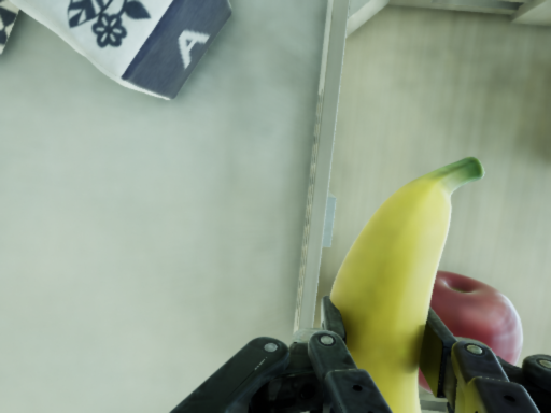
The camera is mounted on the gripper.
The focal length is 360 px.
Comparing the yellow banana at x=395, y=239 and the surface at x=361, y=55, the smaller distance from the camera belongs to the yellow banana at x=395, y=239.
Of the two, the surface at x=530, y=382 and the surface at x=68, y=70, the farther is the surface at x=68, y=70.
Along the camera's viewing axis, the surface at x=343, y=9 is 20 cm out.
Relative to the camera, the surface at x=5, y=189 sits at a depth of 28 cm.
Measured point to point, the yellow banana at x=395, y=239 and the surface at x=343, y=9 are 14 cm apart.
